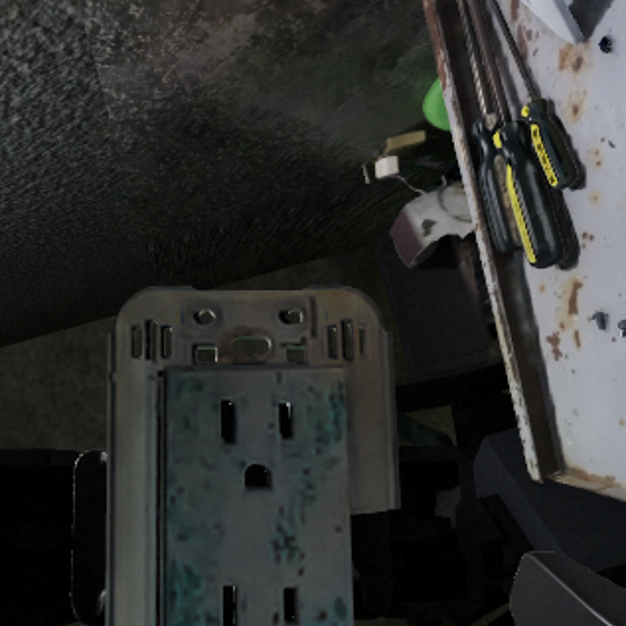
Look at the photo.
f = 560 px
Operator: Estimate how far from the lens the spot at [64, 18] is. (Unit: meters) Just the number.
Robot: 0.412
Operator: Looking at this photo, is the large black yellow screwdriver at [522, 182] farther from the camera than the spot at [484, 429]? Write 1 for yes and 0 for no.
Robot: 0
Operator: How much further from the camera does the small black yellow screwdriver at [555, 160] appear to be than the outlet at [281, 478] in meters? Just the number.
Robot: 0.258
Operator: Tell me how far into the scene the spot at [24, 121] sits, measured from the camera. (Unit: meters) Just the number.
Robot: 0.521
